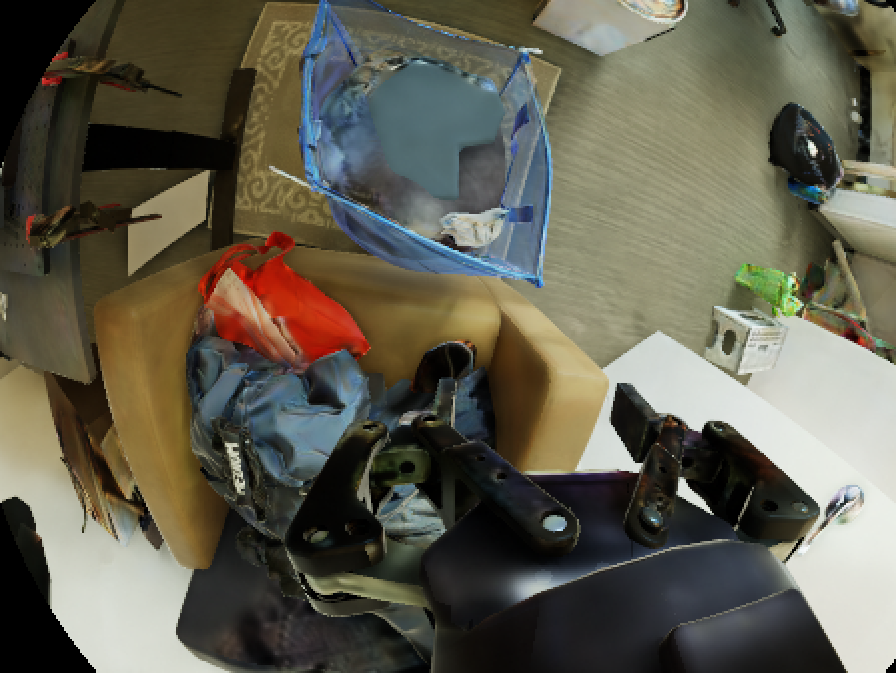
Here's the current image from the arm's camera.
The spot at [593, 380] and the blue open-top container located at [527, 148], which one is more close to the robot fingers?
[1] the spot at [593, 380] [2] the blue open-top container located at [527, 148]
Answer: 1
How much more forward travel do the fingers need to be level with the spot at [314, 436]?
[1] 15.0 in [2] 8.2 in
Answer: 2
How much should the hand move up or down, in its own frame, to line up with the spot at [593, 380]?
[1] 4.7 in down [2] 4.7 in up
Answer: 1
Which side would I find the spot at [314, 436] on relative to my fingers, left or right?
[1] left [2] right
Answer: 1
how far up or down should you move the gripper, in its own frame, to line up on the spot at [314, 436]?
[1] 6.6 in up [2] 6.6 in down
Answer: 2
